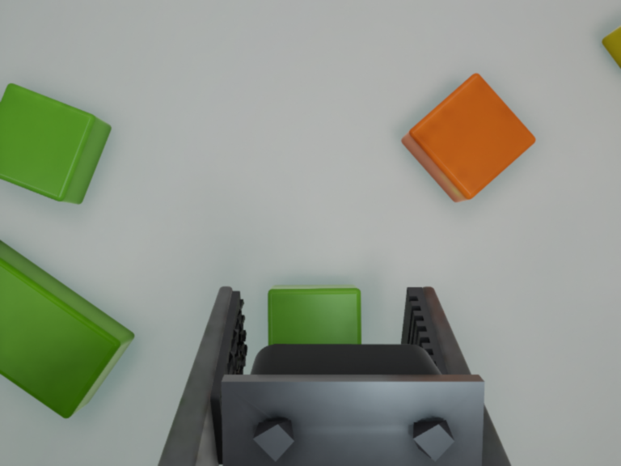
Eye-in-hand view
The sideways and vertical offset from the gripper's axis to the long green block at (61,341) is 80 millimeters to the left and 14 millimeters down.
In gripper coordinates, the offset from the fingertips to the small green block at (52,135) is 83 millimeters to the left, 40 millimeters up and 39 millimeters forward.
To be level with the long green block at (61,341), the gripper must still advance 7 millimeters.
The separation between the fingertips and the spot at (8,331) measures 97 millimeters.
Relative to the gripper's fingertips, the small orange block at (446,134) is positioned 38 millimeters to the right, 40 millimeters up and 41 millimeters forward.
